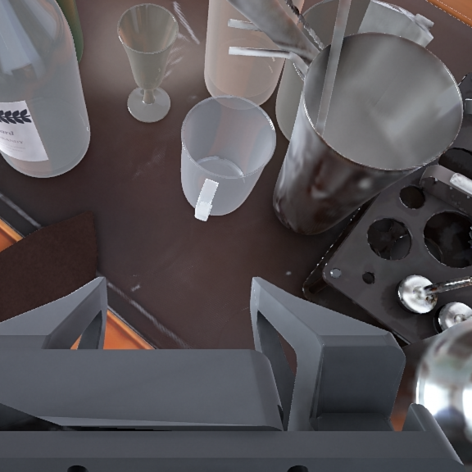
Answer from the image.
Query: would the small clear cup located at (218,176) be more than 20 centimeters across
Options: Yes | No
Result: No
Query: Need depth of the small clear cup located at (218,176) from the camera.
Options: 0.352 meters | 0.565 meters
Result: 0.352 meters
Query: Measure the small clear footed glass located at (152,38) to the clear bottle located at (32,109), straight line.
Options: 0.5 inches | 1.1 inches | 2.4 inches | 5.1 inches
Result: 5.1 inches
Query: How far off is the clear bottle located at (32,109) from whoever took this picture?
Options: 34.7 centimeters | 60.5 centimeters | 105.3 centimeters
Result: 34.7 centimeters
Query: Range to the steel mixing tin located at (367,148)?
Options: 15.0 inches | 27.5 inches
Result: 15.0 inches
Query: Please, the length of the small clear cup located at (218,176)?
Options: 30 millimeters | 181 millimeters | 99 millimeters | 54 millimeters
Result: 99 millimeters
